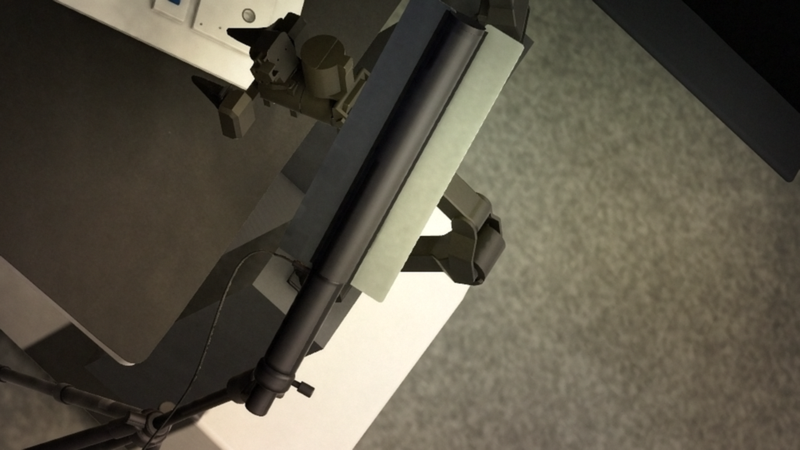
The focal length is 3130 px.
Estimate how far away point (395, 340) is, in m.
5.19
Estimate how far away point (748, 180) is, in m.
6.04
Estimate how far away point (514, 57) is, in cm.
366.7
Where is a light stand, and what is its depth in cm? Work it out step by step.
Position in the image: (372, 164)
Edge pixels: (245, 407), (474, 19)
Span in pixels = sqrt((474 - 245)^2 + (407 - 19)^2) = 451 px
Physical span: about 56.7 cm
Depth = focal length * physical span / span in pixels = 3130 * 56.7 / 451 = 393.5 cm
